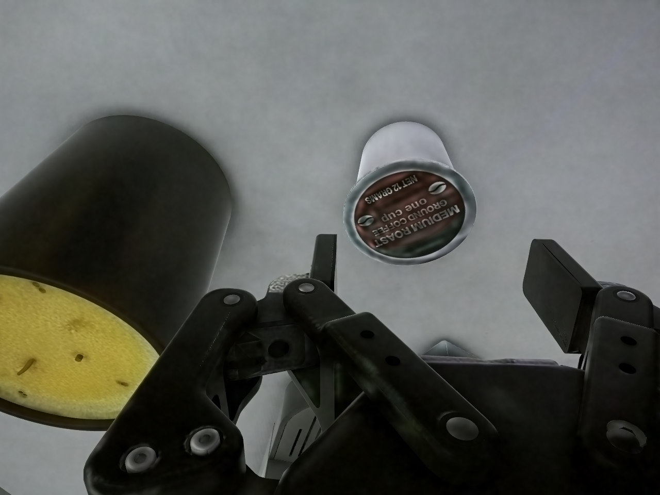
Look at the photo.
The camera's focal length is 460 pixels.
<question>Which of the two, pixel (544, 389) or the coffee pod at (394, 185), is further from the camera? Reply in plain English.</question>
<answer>As for pixel (544, 389) and the coffee pod at (394, 185), the farther away is the coffee pod at (394, 185).</answer>
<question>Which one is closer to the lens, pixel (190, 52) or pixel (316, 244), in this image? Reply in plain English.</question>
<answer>In the depth comparison of pixel (190, 52) and pixel (316, 244), the closer one is pixel (316, 244).</answer>
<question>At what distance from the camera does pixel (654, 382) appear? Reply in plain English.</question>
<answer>The picture puts pixel (654, 382) at a depth of 0.081 m.</answer>
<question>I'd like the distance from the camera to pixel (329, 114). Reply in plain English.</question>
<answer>Seen from the camera, pixel (329, 114) lies at a depth of 0.198 m.</answer>
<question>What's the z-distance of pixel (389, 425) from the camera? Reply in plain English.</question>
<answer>The range from the camera to pixel (389, 425) is 0.080 m.</answer>
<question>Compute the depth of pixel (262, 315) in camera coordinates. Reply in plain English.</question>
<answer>From where the picture was taken, pixel (262, 315) is about 0.117 m away.</answer>
